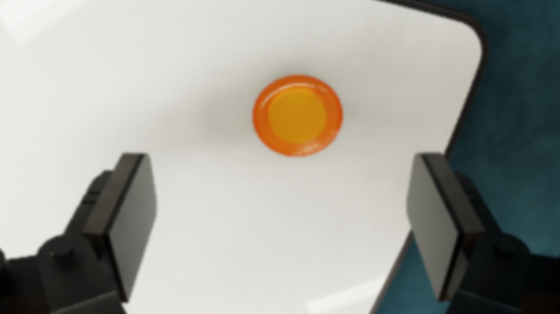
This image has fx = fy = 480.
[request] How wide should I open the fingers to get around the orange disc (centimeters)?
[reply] 2.8 centimeters
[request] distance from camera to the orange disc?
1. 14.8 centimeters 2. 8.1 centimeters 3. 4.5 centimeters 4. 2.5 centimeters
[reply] 1. 14.8 centimeters
